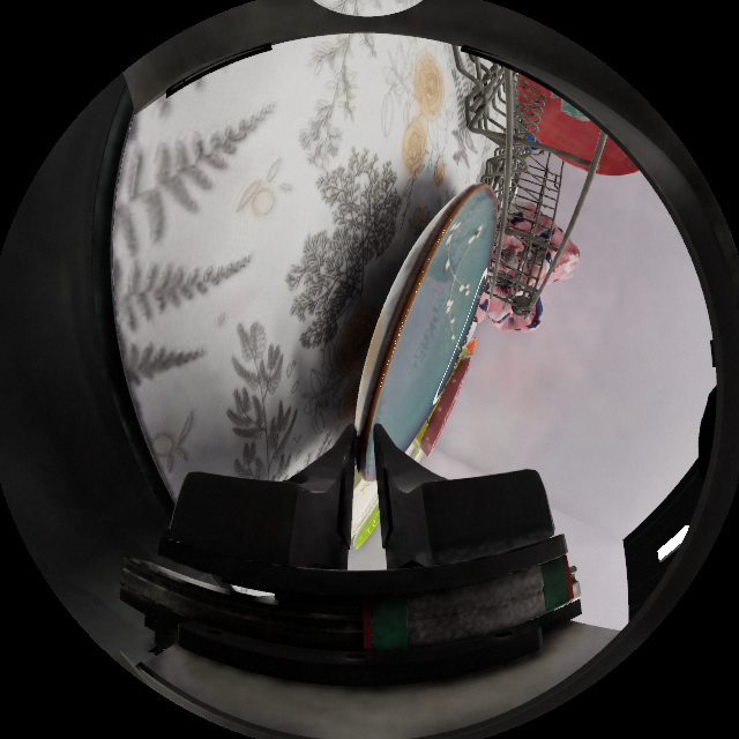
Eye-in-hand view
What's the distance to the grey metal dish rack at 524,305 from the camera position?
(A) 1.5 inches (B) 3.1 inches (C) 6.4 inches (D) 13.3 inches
D
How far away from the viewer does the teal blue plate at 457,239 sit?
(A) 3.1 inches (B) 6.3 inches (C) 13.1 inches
B
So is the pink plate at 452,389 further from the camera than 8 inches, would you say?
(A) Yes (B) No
A
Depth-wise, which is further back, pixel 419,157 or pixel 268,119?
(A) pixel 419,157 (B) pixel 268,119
A
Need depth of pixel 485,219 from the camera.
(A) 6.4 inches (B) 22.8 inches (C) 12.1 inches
A
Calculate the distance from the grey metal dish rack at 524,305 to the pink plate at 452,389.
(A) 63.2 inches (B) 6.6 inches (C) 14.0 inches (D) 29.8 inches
B
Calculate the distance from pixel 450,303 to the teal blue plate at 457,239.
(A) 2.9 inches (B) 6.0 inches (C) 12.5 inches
A
